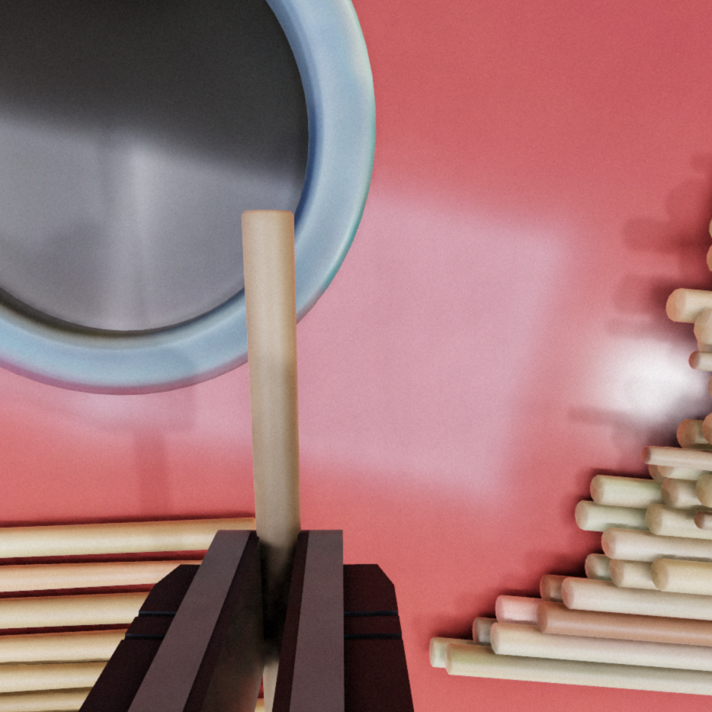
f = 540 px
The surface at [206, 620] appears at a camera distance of 6.0 centimeters.
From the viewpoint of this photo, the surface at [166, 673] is 5.2 centimeters away.
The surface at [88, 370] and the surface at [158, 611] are 8.1 centimeters apart.
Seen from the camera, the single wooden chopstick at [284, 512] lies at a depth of 7.5 centimeters.
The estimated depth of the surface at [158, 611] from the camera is 6.7 centimeters.
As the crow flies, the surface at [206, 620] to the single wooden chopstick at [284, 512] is 1.9 centimeters.
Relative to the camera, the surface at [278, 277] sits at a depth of 6.8 centimeters.
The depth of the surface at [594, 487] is 14.1 centimeters.
